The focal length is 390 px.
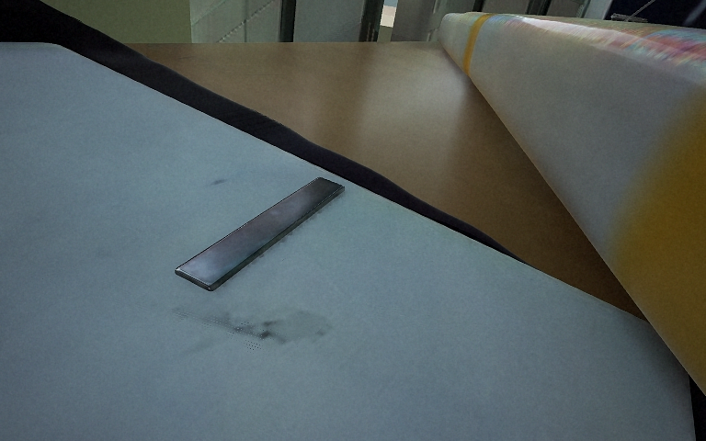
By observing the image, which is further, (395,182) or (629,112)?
(395,182)

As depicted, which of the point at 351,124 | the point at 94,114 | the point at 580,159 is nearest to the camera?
the point at 580,159

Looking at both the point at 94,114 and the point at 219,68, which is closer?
the point at 94,114

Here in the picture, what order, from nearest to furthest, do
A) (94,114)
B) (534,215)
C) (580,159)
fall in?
1. (580,159)
2. (94,114)
3. (534,215)

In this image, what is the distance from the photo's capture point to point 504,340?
0.253 ft

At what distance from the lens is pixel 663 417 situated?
68 mm

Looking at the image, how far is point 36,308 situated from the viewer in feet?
0.21

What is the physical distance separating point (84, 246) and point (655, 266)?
0.11m

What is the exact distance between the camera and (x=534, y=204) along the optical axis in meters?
0.20

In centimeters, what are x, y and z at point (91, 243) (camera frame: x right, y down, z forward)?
(-5.4, 0.5, 8.1)

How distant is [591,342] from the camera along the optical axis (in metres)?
0.08

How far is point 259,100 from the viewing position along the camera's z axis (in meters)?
0.27

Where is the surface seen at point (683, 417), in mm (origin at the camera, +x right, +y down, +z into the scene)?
(58, 34, 68)

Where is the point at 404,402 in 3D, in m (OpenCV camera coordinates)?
(0.008, 0.029, 0.061)

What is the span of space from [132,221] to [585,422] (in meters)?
0.10

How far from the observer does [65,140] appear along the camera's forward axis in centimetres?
11.9

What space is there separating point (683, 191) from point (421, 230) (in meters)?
0.06

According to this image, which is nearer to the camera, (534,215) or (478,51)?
(534,215)

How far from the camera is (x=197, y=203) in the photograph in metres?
0.10

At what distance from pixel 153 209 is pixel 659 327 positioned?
0.359ft

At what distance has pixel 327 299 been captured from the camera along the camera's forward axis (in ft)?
0.26
